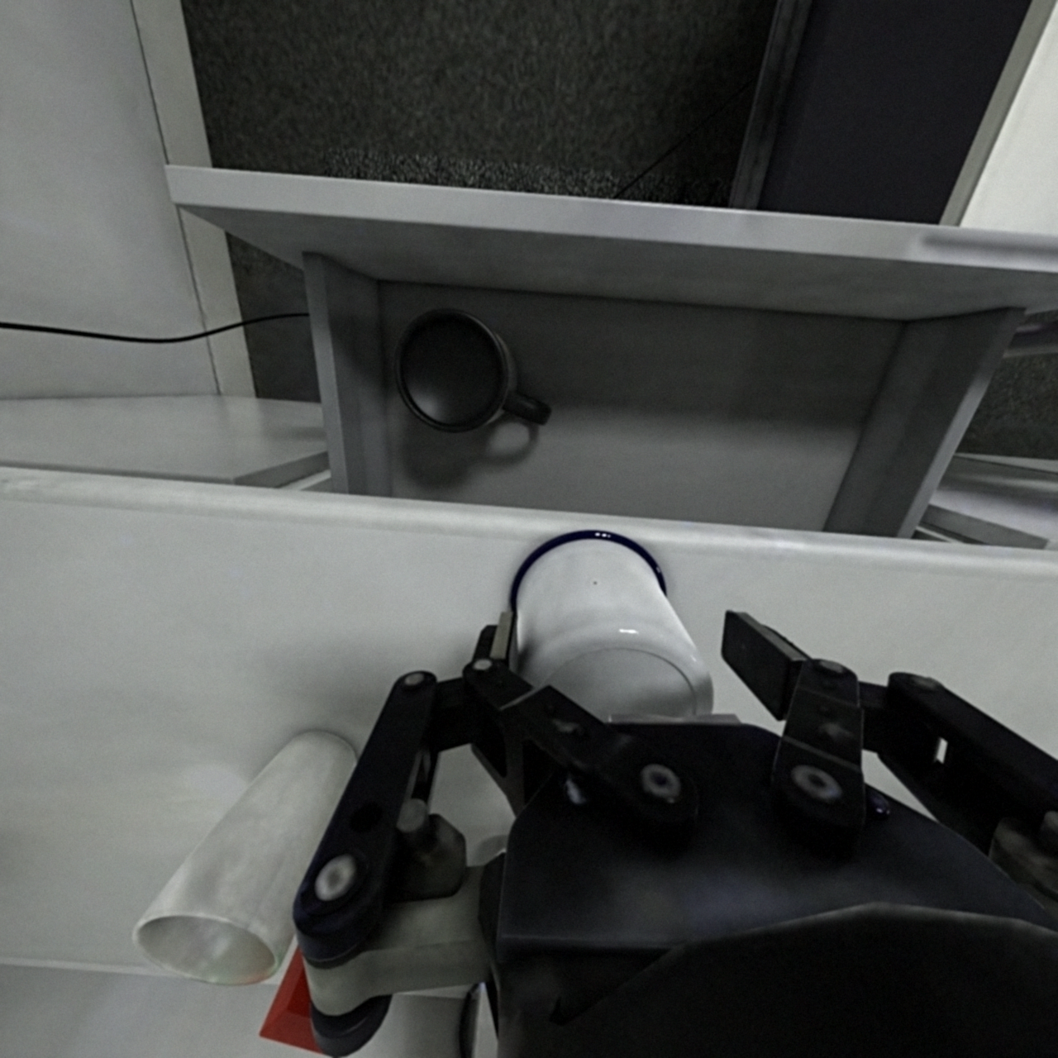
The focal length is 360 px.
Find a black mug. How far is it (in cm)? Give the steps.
Location: (475, 383)
Opposite edges: (416, 418), (509, 350)
Size in pixels = √((509 - 416)² + (418 - 350)²) = 115 px
Real size ≈ 9.1 cm
Distance from the camera = focal length · real size / size in pixels = 360 · 9.1 / 115 = 28.5 cm
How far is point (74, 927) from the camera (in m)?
0.379
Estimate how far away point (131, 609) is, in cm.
22.7
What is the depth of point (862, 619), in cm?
21.6
